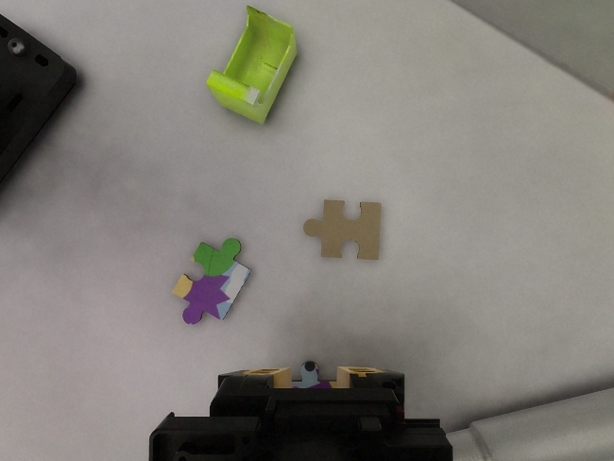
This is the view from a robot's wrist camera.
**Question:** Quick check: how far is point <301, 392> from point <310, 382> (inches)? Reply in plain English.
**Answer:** 4.2 inches

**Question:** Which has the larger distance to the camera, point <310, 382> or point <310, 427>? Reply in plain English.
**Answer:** Point <310, 382>.

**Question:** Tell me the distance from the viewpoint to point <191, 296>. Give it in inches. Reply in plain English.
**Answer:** Point <191, 296> sits about 8.1 inches away.

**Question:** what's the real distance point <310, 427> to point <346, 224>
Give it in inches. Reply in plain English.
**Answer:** Straight line: 5.3 inches.

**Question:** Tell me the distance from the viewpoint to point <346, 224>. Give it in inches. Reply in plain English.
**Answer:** 8.0 inches from the camera.

